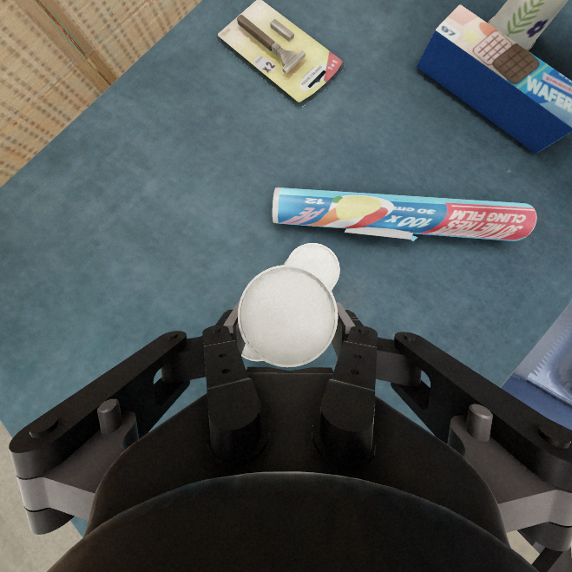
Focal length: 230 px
Along the gripper's pointing direction, how far is the fingertip plane from the yellow razor package at (286, 50), in centimetres? Reply in plain English. Around 24.8 cm to go.
For a straight-on approach to the yellow razor package at (286, 50), what lateral and vertical repositioning does the gripper need first, in centimetres? Reply in plain English. 0.4 cm left and 30.6 cm up.
